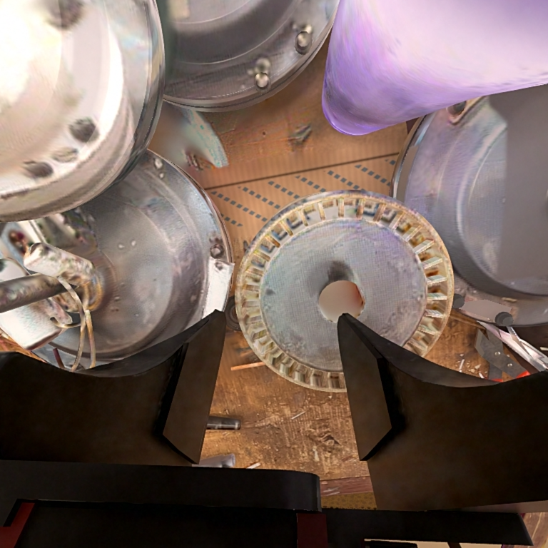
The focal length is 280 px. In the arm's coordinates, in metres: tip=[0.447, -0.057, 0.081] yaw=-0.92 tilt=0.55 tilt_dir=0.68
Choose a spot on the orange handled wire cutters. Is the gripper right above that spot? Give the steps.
Orange handled wire cutters: at (487, 348)
Going straight down, the gripper lands at: (281, 296)
Gap right in the image ≈ 0.183 m
Gap up in the image ≈ -0.074 m
Image right, in the arm's axes = (cos(yaw), sin(yaw)) = (cos(-0.92), sin(-0.92)) = (0.606, -0.796)
Image up, in the arm's axes = (-sin(yaw), cos(yaw)) = (0.796, 0.606)
Move = gap right × image right + gap up × image up = 0.183 × (0.606, -0.796) + (-0.074) × (0.796, 0.606) = (0.052, -0.191) m
New position = tip + move = (0.447, -0.057) + (0.052, -0.191) = (0.499, -0.248) m
Distance to move = √(0.052² + (-0.191)²) = 0.198 m
Lined up (within 0.02 m)? 0.198 ≥ 0.02, so no
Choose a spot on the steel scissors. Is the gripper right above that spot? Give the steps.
Steel scissors: at (526, 350)
Going straight down, the gripper lands at: (281, 296)
Gap right in the image ≈ 0.220 m
Gap up in the image ≈ -0.077 m
Image right, in the arm's axes = (cos(yaw), sin(yaw)) = (cos(-0.92), sin(-0.92)) = (0.606, -0.796)
Image up, in the arm's axes = (-sin(yaw), cos(yaw)) = (0.796, 0.606)
Move = gap right × image right + gap up × image up = 0.220 × (0.606, -0.796) + (-0.077) × (0.796, 0.606) = (0.072, -0.222) m
New position = tip + move = (0.447, -0.057) + (0.072, -0.222) = (0.519, -0.279) m
Distance to move = √(0.072² + (-0.222)²) = 0.233 m
Lined up (within 0.02 m)? 0.233 ≥ 0.02, so no
